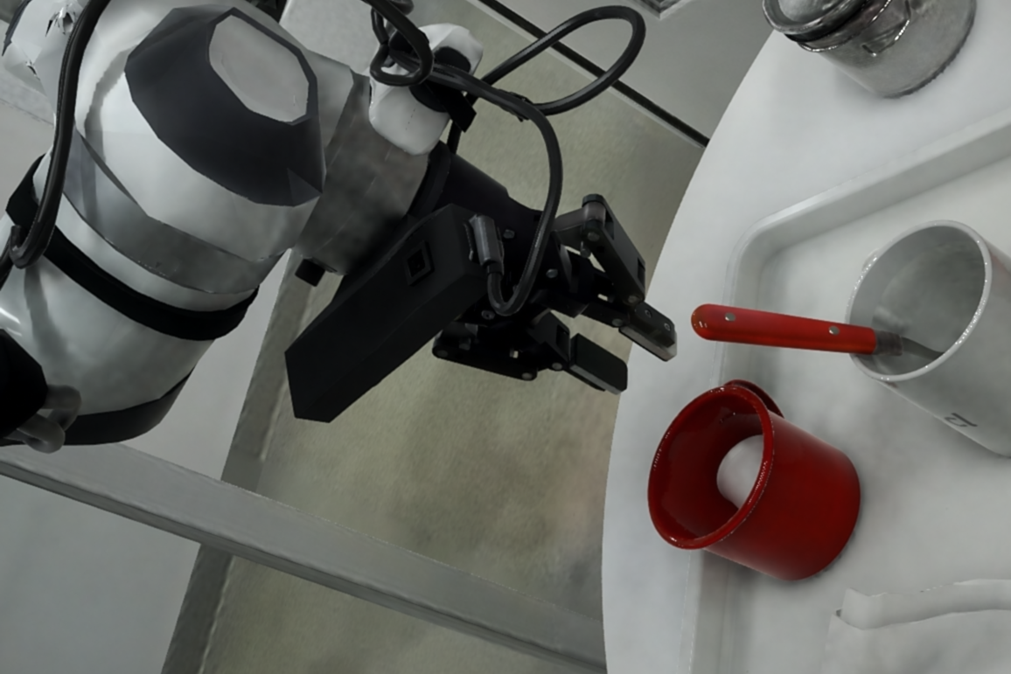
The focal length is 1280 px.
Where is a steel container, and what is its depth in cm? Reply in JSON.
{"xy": [944, 12], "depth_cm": 76.7}
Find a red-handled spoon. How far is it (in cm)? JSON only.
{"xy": [792, 331], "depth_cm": 58.6}
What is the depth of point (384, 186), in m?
0.580
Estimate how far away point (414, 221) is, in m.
0.586
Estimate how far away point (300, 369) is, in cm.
59.6
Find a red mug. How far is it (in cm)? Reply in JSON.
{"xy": [766, 535], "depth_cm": 65.8}
